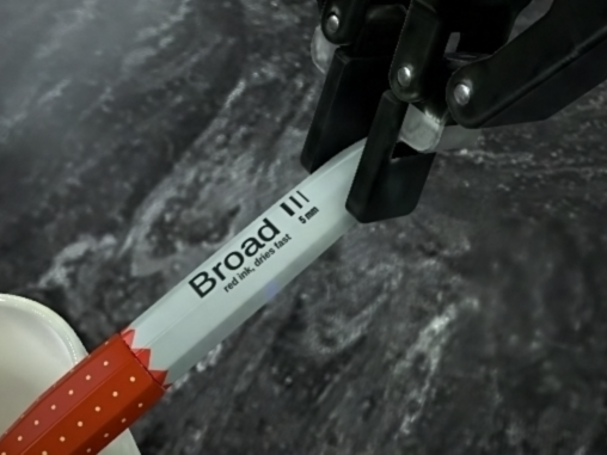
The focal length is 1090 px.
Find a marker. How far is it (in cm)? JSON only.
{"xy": [178, 321], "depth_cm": 28.0}
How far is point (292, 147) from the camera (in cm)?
57.7
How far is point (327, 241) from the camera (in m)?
0.288
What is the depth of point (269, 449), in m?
0.458
